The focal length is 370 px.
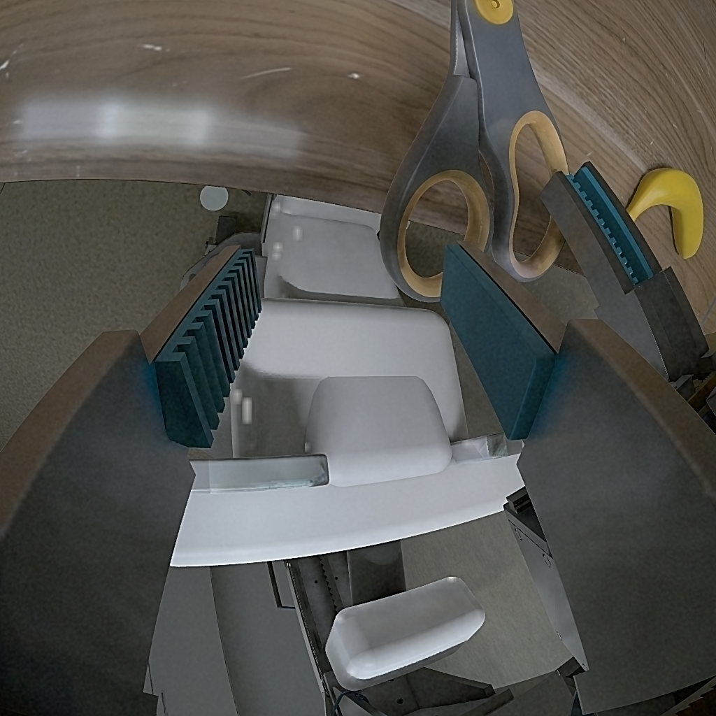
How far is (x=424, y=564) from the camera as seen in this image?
4.993 ft

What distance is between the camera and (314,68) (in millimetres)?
126

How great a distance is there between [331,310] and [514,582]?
117.1 cm

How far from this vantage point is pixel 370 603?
332 mm

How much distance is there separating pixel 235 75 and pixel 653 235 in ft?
1.207

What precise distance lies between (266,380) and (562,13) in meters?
0.423

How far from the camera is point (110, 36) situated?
86 mm

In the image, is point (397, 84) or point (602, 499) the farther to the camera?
point (397, 84)

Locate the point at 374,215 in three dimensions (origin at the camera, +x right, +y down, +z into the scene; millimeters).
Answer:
(29, -251, 616)

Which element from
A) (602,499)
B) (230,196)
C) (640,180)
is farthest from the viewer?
(230,196)

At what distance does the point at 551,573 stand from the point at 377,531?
1.035 feet

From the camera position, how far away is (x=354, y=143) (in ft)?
0.508

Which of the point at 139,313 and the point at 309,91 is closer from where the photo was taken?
the point at 309,91

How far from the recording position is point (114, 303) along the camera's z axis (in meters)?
0.963

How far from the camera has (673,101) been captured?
17.3 cm

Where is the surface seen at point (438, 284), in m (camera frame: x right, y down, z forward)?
(0.029, -0.027, 0.129)

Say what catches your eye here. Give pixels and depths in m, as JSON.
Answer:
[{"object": "yellow toy banana", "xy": [675, 187], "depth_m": 0.194}]

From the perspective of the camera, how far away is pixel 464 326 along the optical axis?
0.072 m
